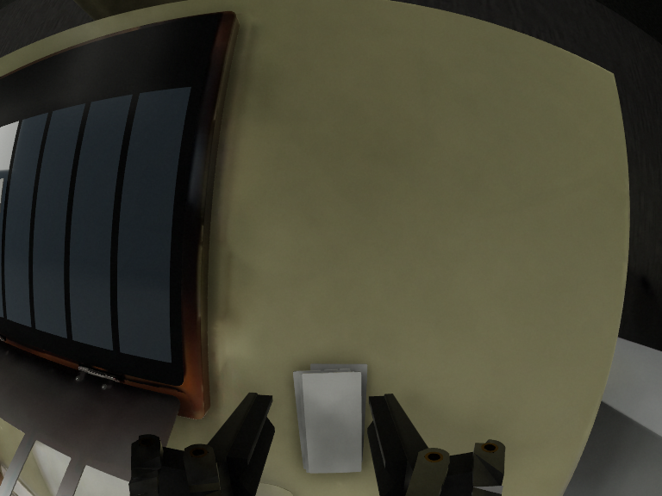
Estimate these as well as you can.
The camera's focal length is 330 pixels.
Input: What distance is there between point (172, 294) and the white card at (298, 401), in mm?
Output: 99 millimetres
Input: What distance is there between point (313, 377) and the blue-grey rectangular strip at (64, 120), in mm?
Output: 256 millimetres
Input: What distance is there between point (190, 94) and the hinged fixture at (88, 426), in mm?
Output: 216 millimetres
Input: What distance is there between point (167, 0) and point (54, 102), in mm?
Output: 340 millimetres
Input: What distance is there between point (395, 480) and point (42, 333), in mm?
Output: 258 millimetres
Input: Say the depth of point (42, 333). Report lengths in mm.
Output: 174 millimetres
